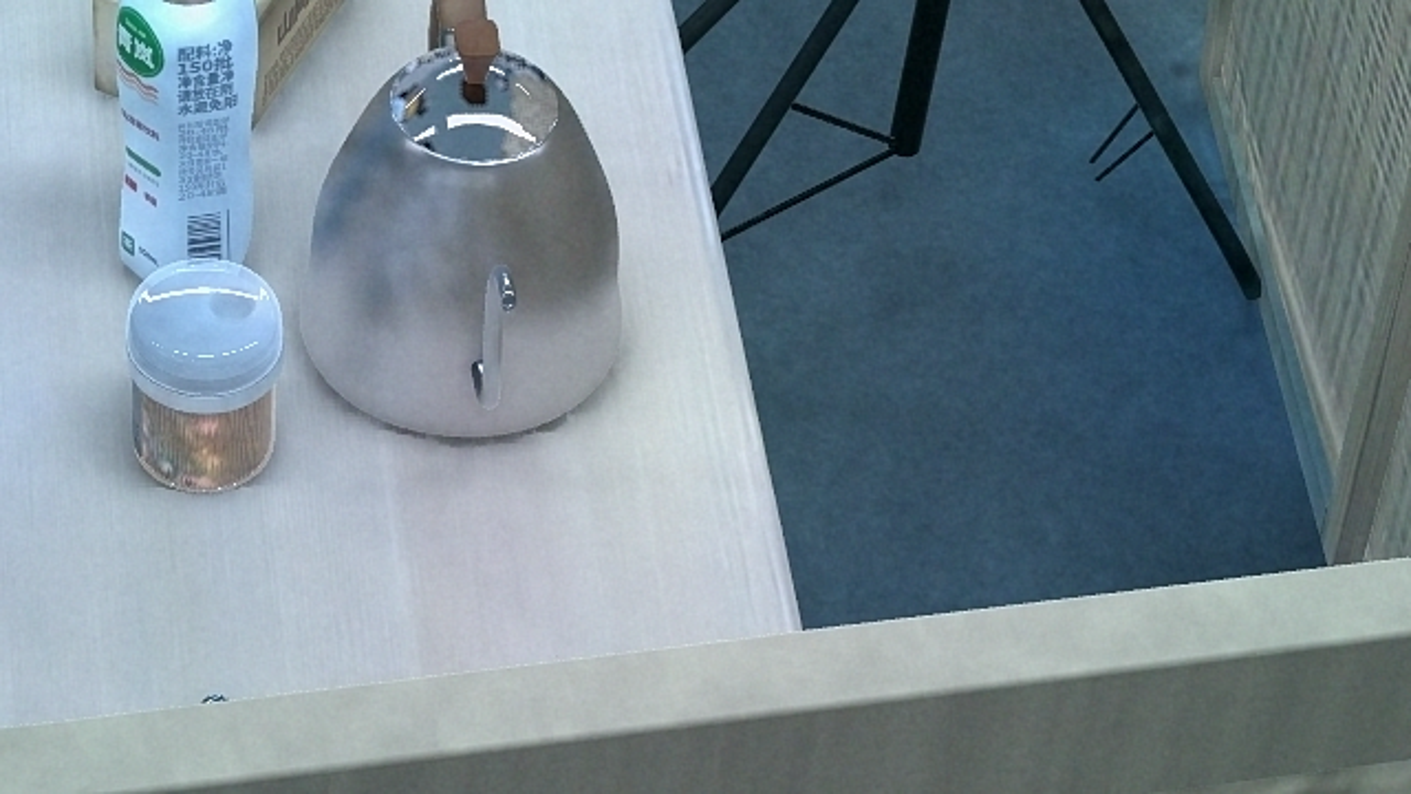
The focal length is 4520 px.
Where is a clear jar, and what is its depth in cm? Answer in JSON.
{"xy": [237, 453], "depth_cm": 208.1}
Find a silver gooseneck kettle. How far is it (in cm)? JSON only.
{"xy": [439, 259], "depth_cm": 206.5}
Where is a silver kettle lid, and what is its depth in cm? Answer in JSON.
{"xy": [448, 93], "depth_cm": 205.8}
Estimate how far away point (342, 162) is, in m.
2.100
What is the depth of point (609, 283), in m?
2.127
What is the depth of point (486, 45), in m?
2.042
